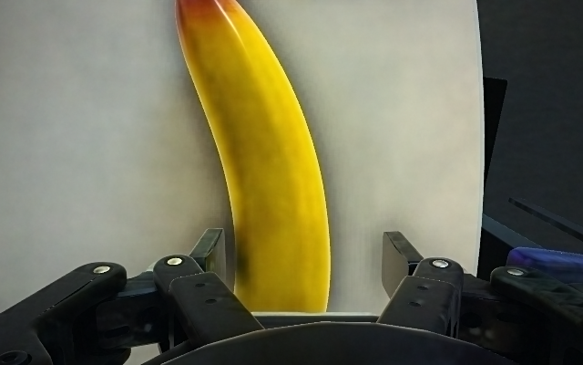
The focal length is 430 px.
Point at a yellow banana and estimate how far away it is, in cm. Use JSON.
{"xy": [232, 84], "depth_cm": 14.3}
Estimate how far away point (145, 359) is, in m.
0.197
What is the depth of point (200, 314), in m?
0.083
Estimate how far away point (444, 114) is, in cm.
17.9
